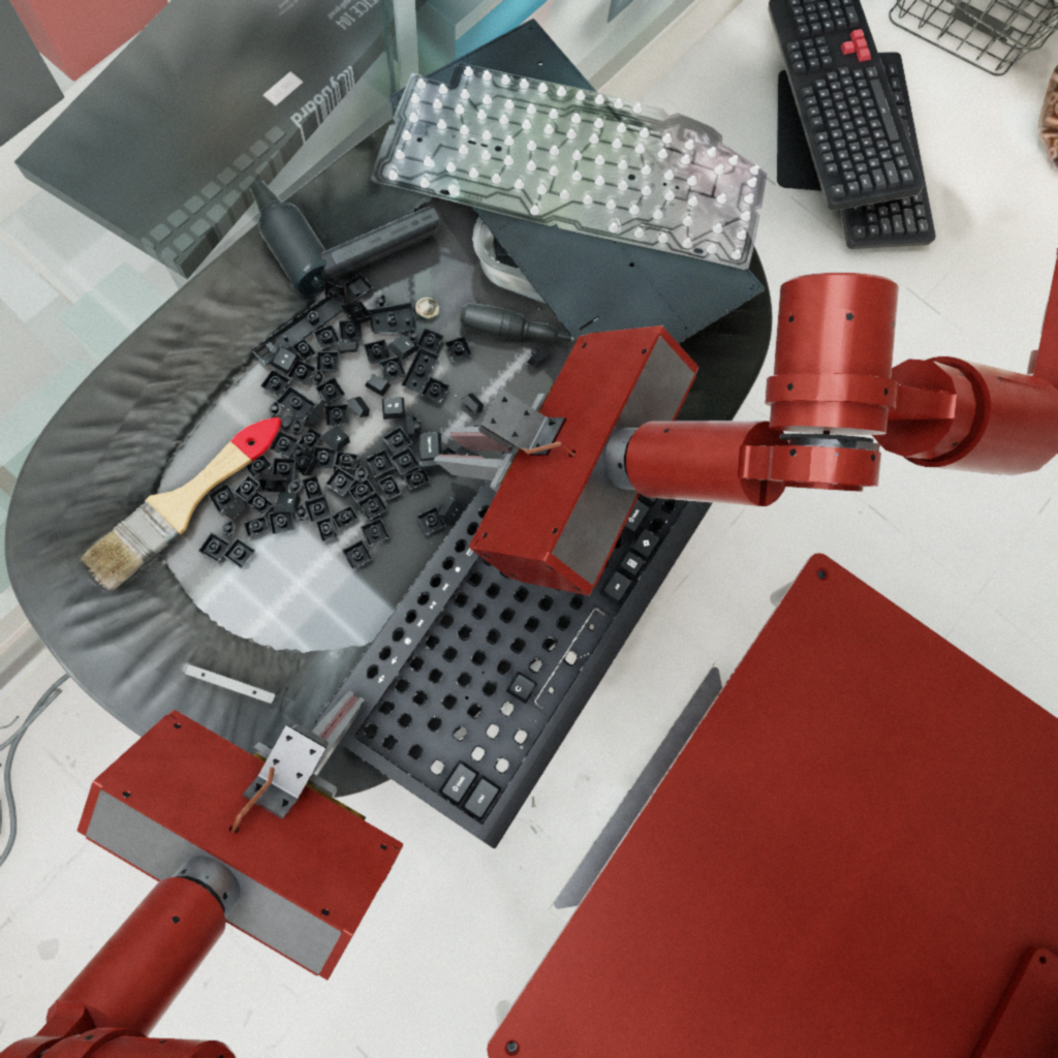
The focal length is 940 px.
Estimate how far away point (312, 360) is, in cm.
76.5
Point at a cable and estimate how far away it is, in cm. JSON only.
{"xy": [18, 734], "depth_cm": 108.0}
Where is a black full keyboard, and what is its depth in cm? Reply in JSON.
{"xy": [837, 112], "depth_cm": 129.7}
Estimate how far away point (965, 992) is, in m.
0.847
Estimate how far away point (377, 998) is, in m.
1.045
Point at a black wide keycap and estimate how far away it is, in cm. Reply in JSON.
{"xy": [404, 321], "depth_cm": 77.8}
